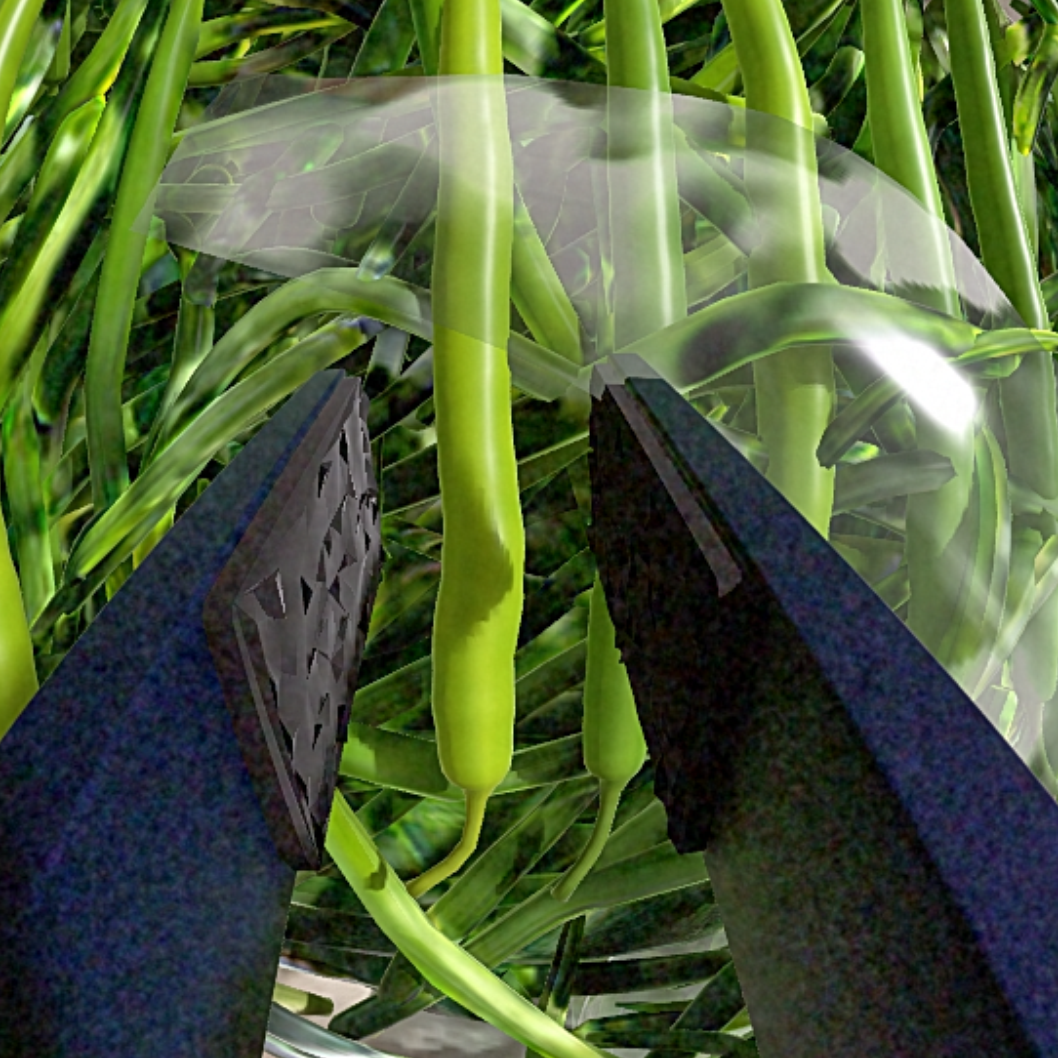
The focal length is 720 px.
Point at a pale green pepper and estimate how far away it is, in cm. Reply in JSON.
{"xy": [488, 506], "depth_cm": 11.0}
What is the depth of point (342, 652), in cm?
6.3
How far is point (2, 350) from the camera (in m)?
0.118
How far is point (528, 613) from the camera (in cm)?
13.6
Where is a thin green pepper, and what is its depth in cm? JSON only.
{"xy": [887, 77], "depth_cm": 11.0}
